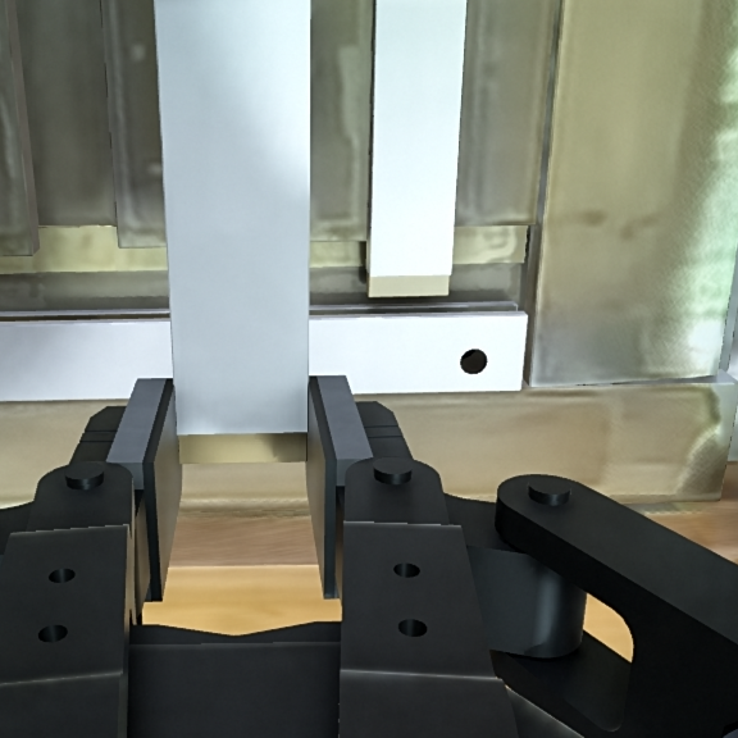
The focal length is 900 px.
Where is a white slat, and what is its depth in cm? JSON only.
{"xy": [263, 415], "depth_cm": 15.2}
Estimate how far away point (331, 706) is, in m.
0.076
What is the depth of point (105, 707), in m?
0.064
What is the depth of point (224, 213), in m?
0.140
